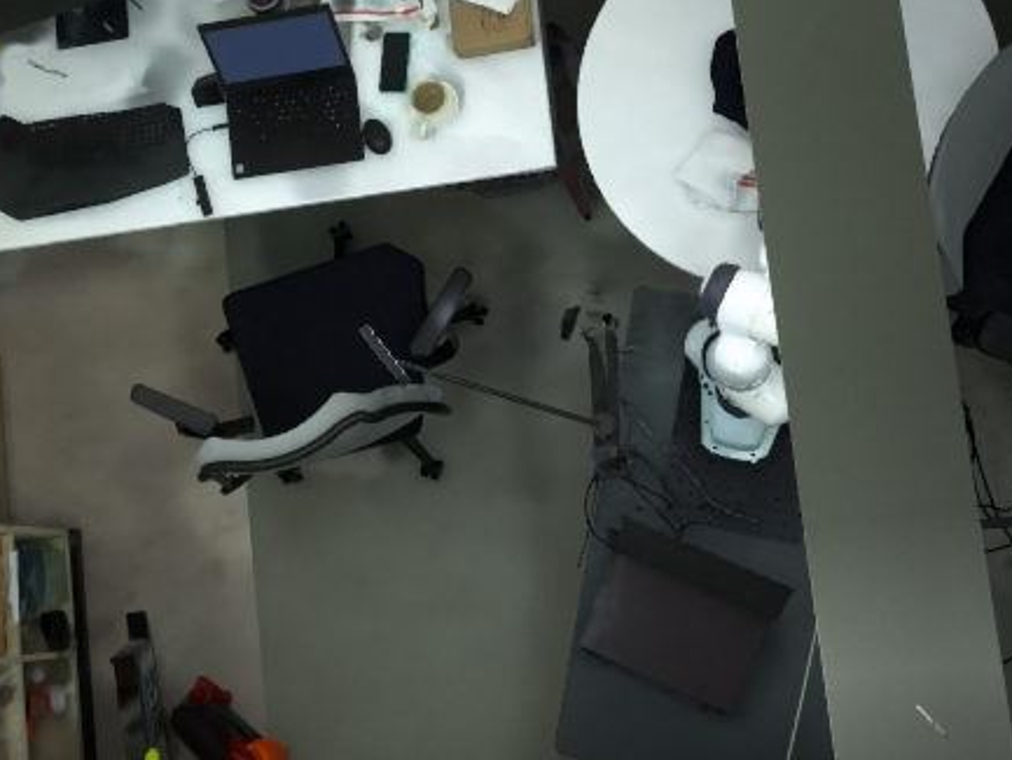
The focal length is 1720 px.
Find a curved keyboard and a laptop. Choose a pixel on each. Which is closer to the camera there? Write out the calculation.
Curved keyboard: at (94, 176), depth ≈ 425.7 cm
Laptop: at (678, 585), depth ≈ 359.5 cm
Compare the depths: 359.5 < 425.7
Closer: laptop
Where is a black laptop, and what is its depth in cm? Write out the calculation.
Position in the image: (276, 120)
Edges: (269, 12), (296, 170)
Apparent span = √((296 - 269)² + (170 - 12)²) = 160 px
True span ≈ 38.3 cm
Depth = focal length × true span / apparent span = 1720 × 38.3 / 160 = 411.7 cm
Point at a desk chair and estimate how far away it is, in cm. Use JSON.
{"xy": [307, 365], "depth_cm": 434.7}
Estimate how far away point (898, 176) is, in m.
1.795
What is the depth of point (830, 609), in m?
1.760
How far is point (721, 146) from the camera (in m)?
3.814
